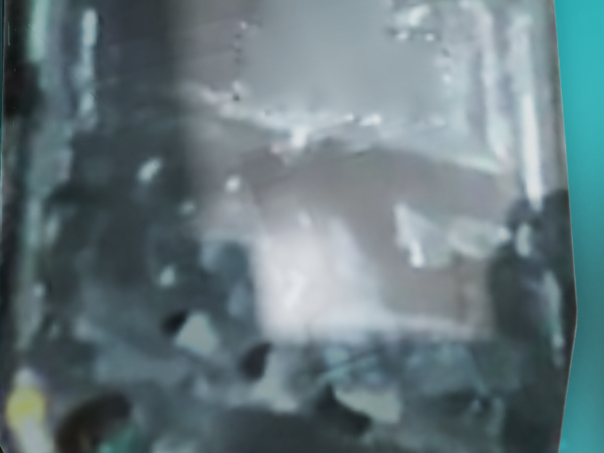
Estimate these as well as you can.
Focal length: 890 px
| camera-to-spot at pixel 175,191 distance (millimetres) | 121 |
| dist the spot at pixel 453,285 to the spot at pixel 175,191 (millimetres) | 40 |
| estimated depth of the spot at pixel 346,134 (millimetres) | 126 |
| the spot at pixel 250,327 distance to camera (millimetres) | 118 |
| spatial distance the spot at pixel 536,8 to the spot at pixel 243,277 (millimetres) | 62 |
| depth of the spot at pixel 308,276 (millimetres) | 120 |
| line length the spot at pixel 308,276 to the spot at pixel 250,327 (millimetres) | 10 |
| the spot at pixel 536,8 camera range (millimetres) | 135 |
